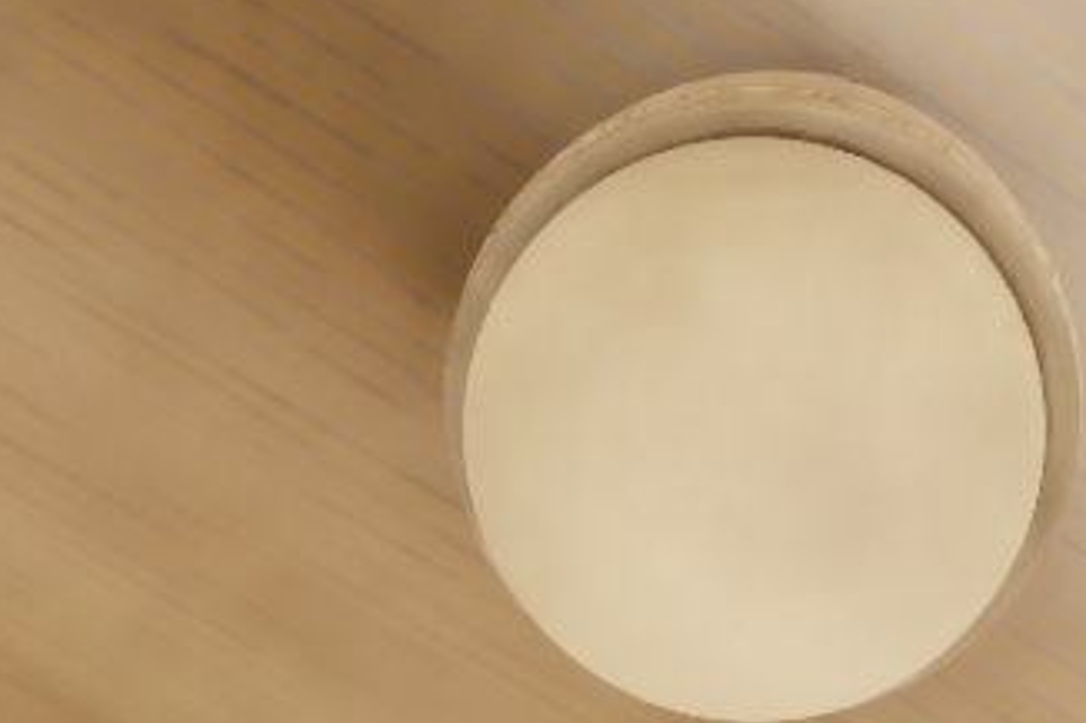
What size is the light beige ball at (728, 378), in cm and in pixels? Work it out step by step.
Real span: about 3.9 cm
Edges: (623, 167), (884, 689)
Span in the image = sqrt((884 - 623)^2 + (689 - 167)^2) = 584 px
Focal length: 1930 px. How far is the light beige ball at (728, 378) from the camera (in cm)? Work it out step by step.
Depth = focal length * real span / span in the image = 1930 * 3.9 / 584 = 12.9 cm
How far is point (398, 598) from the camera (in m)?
0.207
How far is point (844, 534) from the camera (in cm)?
12.0
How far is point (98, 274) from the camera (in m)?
0.196
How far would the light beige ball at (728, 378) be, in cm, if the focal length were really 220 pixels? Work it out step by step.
Depth = focal length * real span / span in the image = 220 * 3.9 / 584 = 1.5 cm
